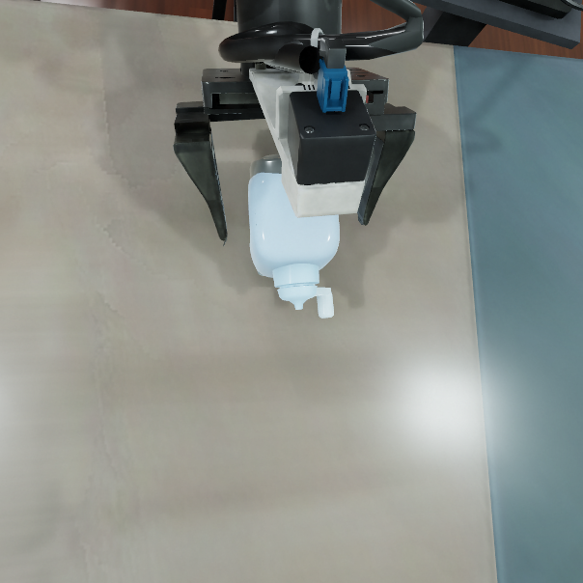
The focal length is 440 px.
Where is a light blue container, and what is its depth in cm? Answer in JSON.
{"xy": [297, 254], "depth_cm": 26.7}
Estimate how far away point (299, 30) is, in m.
0.20
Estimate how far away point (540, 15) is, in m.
0.45
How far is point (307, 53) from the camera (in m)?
0.17
